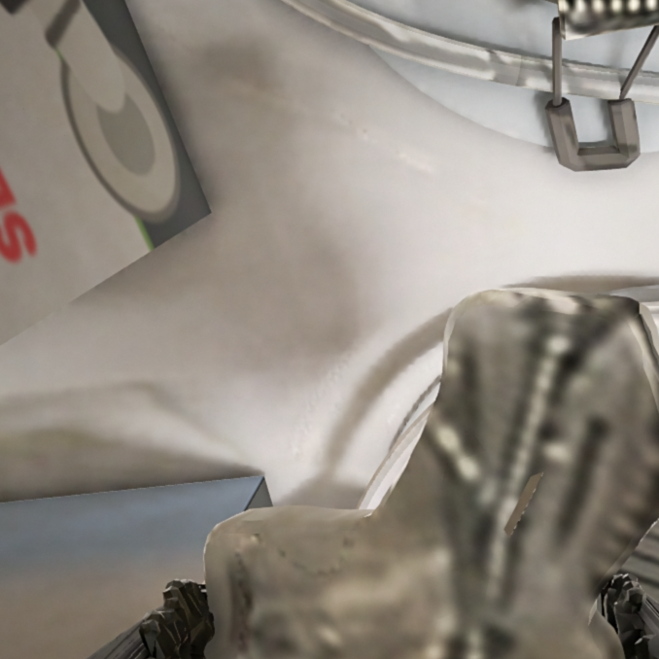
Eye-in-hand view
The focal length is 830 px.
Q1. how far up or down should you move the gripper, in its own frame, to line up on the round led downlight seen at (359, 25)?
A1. up: 5.8 centimetres

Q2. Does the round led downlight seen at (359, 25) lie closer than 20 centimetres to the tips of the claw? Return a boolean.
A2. true

